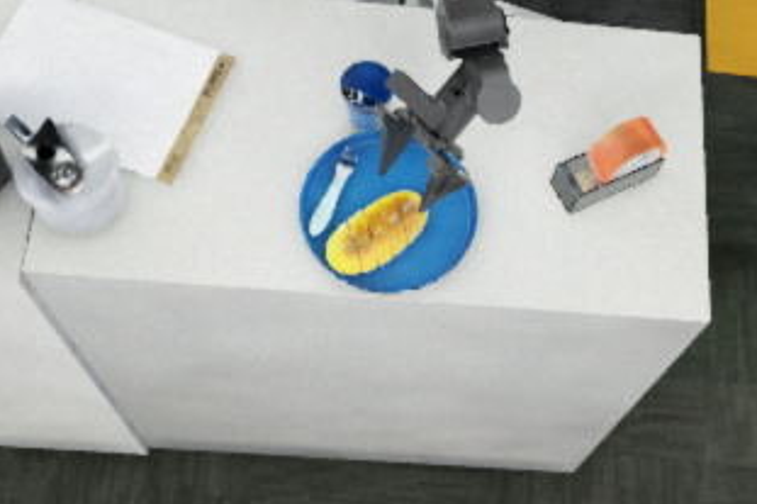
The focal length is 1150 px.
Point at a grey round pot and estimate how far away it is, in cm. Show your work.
Position in the image: (105, 210)
Edge pixels: (48, 225), (123, 195)
Size in the image = √((123 - 48)² + (225 - 195)²) = 81 px
Real size ≈ 10.1 cm
Depth = focal length · real size / size in the image = 1150 · 10.1 / 81 = 143.4 cm
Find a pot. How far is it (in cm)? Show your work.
Position in the image: (66, 176)
Edge pixels: (15, 164), (118, 164)
Size in the image = 118 - 15 = 103 px
Real size ≈ 12.6 cm
Depth = focal length · real size / size in the image = 1150 · 12.6 / 103 = 140.7 cm
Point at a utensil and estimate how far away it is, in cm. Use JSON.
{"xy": [320, 227], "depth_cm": 155.0}
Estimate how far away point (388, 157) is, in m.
1.503
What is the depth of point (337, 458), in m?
2.499
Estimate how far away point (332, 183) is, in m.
1.580
